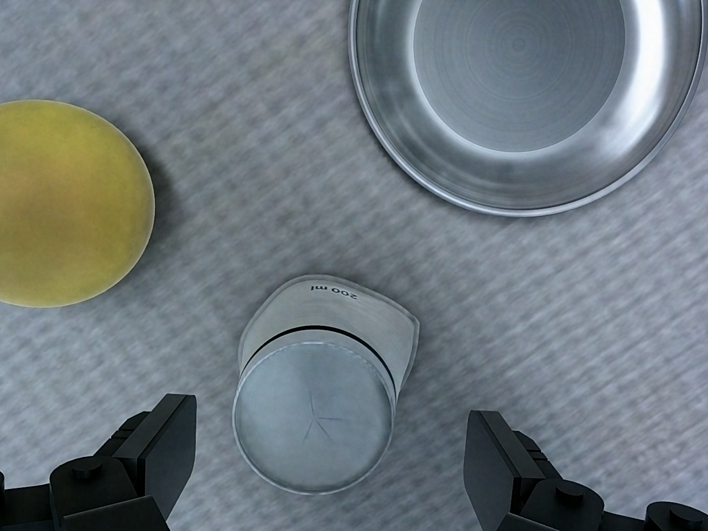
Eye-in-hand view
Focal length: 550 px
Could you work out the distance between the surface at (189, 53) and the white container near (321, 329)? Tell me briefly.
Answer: My estimate is 13.0 centimeters.
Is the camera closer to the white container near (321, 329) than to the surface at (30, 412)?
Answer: Yes
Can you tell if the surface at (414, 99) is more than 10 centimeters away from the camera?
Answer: Yes
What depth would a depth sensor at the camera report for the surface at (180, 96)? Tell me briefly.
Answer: 22.5 centimeters from the camera.
